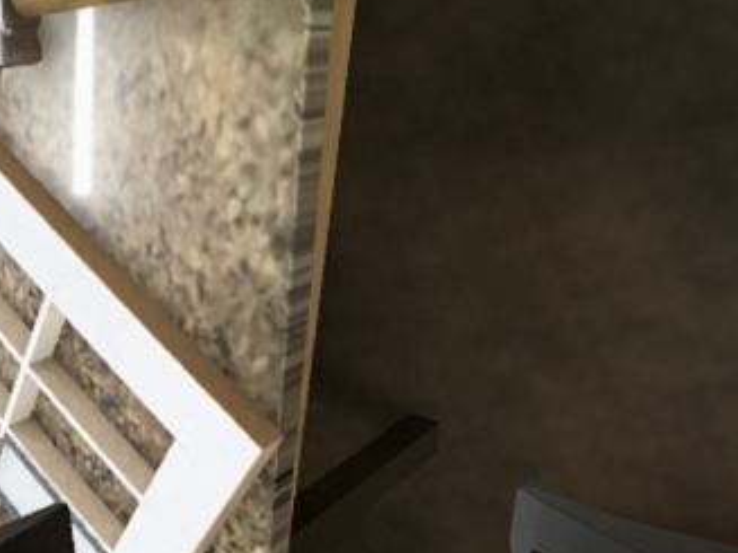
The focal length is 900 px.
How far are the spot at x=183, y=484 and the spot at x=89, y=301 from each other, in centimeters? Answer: 11 cm
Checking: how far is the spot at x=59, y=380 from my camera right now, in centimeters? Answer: 49 cm
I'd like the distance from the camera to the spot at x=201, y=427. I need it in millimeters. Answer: 418 mm
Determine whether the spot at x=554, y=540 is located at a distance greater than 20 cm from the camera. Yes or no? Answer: no
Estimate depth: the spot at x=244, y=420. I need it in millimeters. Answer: 409 mm
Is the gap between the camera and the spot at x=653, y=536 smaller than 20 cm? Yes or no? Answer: yes
